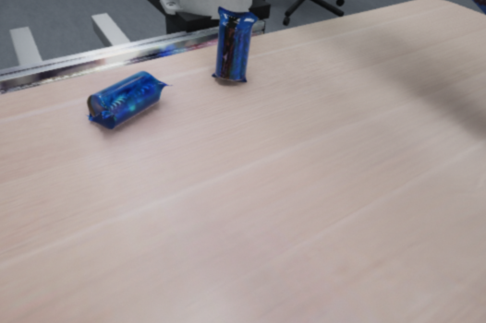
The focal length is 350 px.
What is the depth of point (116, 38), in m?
0.56
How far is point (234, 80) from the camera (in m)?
0.48
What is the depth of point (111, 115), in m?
0.37
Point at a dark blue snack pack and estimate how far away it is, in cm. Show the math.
Position in the image: (119, 110)
Endpoints: (88, 118), (161, 82)
Span in the image = sqrt((161 - 88)^2 + (118 - 82)^2) = 81 px
Real span ≈ 9.3 cm
Distance from the camera = focal length * real span / span in the image = 350 * 9.3 / 81 = 40.2 cm
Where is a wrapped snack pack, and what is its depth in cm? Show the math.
Position in the image: (229, 29)
Endpoints: (226, 79), (238, 12)
Span in the image = sqrt((238 - 226)^2 + (79 - 12)^2) = 68 px
Real span ≈ 8.6 cm
Distance from the camera = focal length * real span / span in the image = 350 * 8.6 / 68 = 44.3 cm
